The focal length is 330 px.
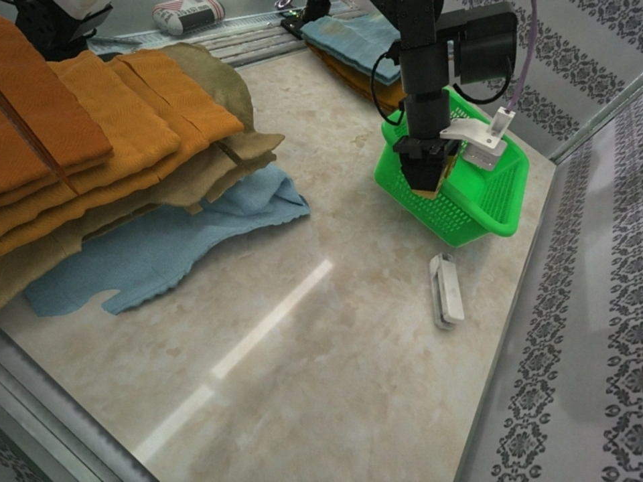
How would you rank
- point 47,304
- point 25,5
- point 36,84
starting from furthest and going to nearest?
point 25,5 > point 47,304 > point 36,84

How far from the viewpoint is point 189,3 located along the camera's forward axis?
27.50 inches

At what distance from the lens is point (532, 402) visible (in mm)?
377

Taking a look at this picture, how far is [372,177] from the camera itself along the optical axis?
2.076 ft

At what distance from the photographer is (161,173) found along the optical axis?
33.9 centimetres

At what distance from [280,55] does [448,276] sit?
0.659 m

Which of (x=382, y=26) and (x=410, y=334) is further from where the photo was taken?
(x=382, y=26)

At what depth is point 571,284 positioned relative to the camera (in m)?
0.473

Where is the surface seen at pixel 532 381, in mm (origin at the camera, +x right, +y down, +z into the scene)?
(281, 187, 402)

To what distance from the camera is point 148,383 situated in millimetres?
355

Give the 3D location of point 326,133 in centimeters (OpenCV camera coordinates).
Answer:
(1.5, -21.8, 66.4)

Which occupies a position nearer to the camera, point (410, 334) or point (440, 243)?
point (410, 334)

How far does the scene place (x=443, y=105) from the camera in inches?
15.16

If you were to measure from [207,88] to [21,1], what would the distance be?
0.235 m

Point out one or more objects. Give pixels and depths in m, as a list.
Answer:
- white stapler (443,302): 0.477 m

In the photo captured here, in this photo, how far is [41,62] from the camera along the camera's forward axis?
332mm

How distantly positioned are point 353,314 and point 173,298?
0.757 ft

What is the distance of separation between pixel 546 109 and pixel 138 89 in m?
1.054
